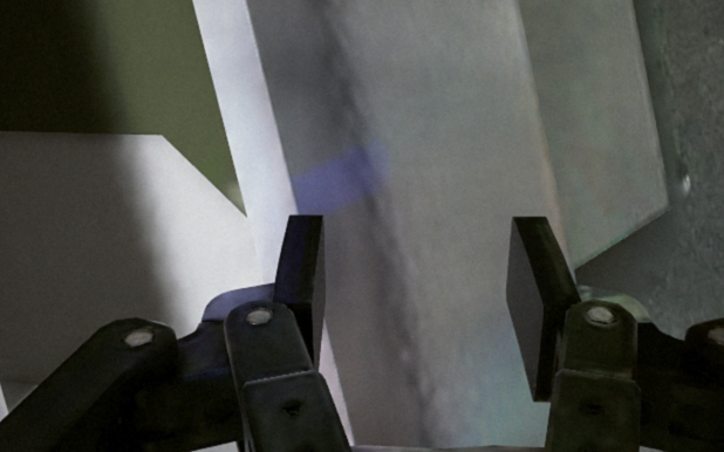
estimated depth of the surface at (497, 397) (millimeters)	261
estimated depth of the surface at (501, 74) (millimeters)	279
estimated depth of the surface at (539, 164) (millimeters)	291
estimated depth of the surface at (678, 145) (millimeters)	999
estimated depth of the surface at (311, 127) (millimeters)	211
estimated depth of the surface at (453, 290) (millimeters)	250
